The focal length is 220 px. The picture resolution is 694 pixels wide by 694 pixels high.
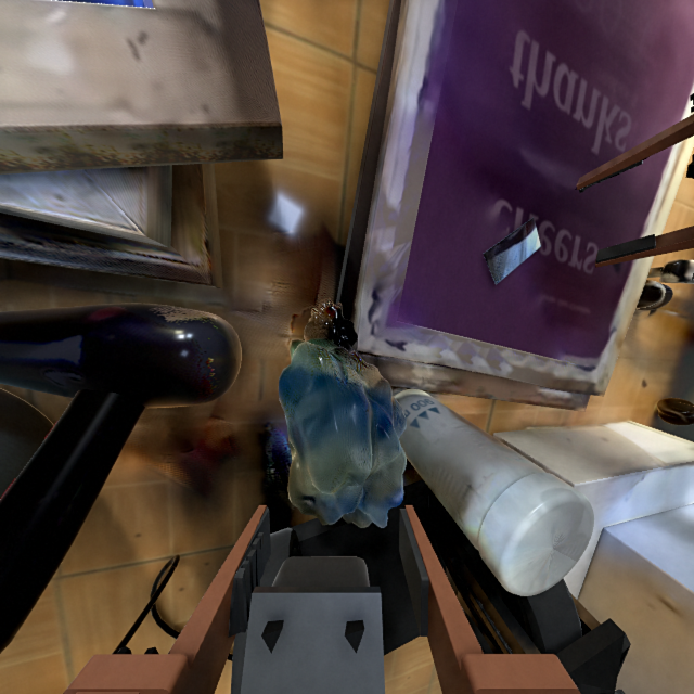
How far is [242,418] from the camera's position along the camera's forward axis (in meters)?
0.280

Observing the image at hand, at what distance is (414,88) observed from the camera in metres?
0.215

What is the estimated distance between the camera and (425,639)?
0.472 m

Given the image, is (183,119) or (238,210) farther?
(238,210)

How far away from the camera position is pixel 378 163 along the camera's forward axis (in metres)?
0.236

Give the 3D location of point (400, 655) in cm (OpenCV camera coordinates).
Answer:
(11.4, 65.7, 46.0)

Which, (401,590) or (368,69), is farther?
(401,590)

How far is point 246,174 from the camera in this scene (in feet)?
0.762

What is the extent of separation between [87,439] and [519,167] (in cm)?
48.8

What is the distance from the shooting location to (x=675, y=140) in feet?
0.520

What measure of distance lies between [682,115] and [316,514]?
71.2 centimetres

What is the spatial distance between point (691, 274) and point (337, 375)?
0.594 metres

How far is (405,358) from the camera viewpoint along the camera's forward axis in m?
0.271

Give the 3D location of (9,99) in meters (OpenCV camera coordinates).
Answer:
(-0.148, -0.109, 0.095)

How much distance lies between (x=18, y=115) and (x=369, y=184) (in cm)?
24.0

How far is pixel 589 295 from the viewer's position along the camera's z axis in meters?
0.333

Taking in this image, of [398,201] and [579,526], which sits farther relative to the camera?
[398,201]
